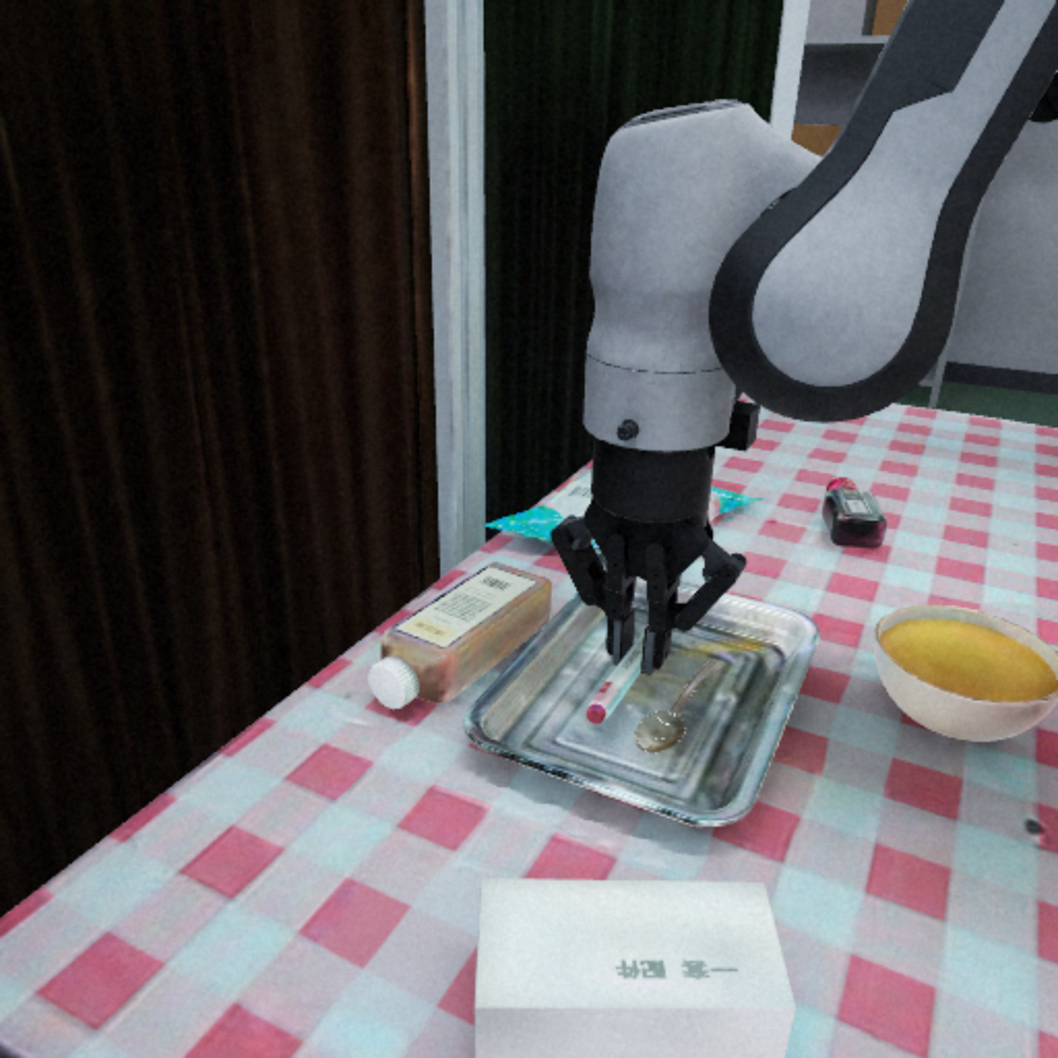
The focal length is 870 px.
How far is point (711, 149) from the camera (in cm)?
43.1
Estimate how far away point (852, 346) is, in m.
0.357
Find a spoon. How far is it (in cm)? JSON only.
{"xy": [658, 728], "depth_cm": 57.5}
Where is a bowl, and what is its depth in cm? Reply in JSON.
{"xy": [972, 668], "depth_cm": 57.8}
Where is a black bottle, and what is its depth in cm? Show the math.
Pixel: (844, 505)
Opposite edges: (822, 518), (883, 518)
Apparent size = 883 - 822 = 61 px
Actual size ≈ 5.9 cm
Distance from the camera = focal length · actual size / apparent size = 870 · 5.9 / 61 = 84.1 cm
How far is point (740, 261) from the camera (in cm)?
37.3
